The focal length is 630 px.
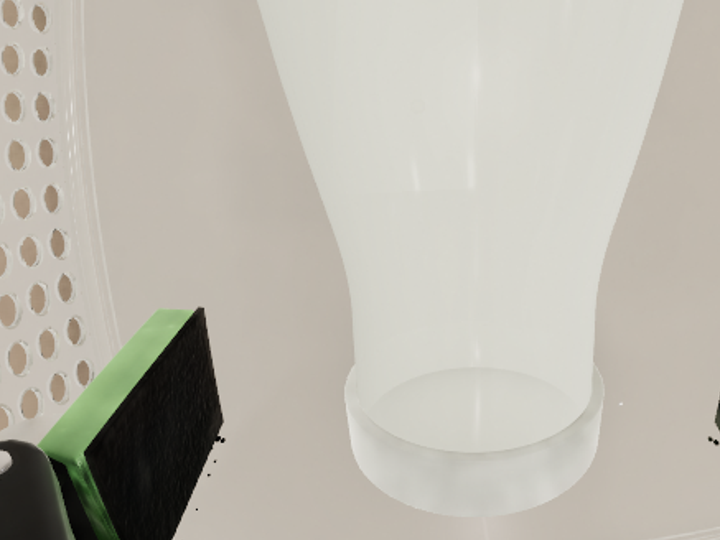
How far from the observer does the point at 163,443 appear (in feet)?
0.271

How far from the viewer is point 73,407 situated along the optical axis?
0.239ft

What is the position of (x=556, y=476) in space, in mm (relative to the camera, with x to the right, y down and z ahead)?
(34, 38, 106)

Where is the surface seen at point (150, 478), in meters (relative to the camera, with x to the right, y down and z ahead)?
(-0.028, 0.027, 0.077)

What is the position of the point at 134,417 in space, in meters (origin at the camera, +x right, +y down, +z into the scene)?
(-0.029, 0.019, 0.075)

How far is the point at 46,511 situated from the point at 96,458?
0.013 metres

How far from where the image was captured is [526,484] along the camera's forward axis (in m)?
0.104

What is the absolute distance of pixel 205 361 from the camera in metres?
0.098

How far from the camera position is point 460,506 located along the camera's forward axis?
10.6 cm

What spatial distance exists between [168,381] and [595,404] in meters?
0.076

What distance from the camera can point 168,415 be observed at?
85 millimetres

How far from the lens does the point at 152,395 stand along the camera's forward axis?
0.263 ft

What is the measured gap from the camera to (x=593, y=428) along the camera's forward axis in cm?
11.0

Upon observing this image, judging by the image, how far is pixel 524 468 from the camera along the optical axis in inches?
4.03

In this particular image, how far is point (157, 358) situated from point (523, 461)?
0.202 ft
